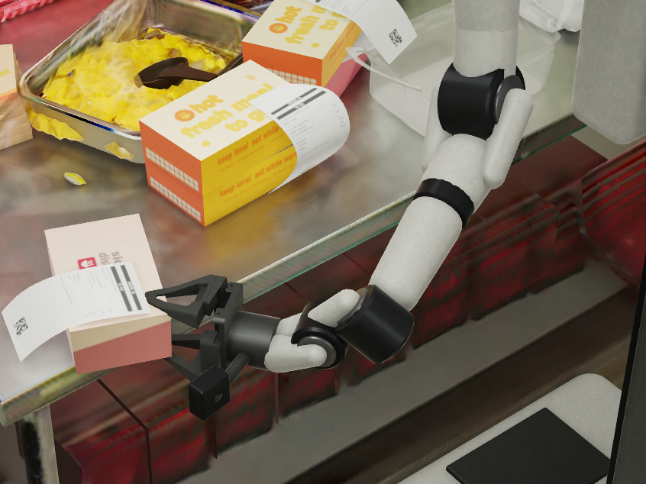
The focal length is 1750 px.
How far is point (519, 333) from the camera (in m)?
2.752
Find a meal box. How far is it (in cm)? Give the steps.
Position in the image: (235, 133)
Edges: (170, 174), (328, 89)
Size in pixels = √((328 - 170)² + (174 - 89)²) = 179 px
Real size ≈ 21.4 cm
Depth = focal length · real size / size in pixels = 1750 · 21.4 / 179 = 209.2 cm
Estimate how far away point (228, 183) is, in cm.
203.7
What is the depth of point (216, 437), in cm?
253.8
